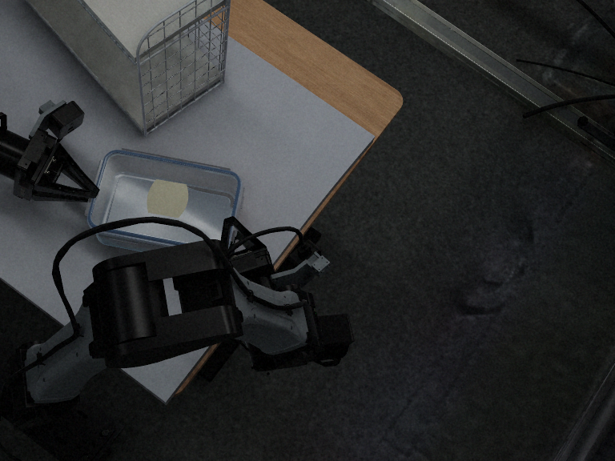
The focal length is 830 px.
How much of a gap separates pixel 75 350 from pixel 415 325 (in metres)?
1.129

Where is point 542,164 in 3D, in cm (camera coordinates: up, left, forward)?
(16.1, -57.3, 201.9)

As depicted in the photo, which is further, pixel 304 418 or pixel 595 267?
pixel 595 267

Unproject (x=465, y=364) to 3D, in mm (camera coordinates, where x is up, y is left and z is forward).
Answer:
(-294, -346, 1812)

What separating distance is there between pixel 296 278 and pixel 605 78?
140.2 cm

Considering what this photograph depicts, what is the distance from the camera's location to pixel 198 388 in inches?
67.94

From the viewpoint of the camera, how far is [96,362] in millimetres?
823

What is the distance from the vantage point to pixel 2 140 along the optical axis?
3.477ft

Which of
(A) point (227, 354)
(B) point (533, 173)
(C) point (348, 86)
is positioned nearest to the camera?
(C) point (348, 86)

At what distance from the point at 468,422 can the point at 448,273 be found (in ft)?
1.098

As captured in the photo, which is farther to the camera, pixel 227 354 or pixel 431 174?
pixel 431 174

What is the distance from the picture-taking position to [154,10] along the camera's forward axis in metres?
1.061

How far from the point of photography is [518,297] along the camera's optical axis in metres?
1.885

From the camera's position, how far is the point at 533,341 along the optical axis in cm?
185.0

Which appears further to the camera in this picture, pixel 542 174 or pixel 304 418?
pixel 542 174

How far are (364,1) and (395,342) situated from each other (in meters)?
0.899

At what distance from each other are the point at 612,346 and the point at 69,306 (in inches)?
56.65

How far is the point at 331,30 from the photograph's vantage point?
6.857 ft

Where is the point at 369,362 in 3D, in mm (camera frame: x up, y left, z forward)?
(-285, -134, 1789)

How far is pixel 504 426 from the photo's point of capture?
69.76 inches

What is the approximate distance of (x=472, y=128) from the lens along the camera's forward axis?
6.670 ft

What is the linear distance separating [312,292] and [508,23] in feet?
2.996

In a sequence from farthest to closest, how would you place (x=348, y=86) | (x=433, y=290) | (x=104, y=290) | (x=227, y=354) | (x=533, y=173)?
(x=533, y=173)
(x=433, y=290)
(x=227, y=354)
(x=348, y=86)
(x=104, y=290)
